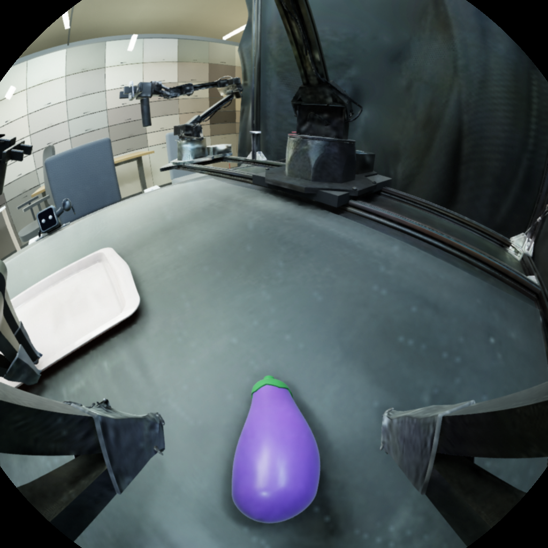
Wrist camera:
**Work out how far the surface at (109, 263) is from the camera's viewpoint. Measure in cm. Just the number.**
20.2

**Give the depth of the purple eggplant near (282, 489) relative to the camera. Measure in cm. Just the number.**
5.2

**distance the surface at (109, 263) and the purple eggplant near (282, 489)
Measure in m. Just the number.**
0.247

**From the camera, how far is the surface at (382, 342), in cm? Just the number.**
14.7

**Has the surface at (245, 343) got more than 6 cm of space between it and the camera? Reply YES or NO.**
YES.

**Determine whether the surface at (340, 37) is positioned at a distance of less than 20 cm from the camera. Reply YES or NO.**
NO.

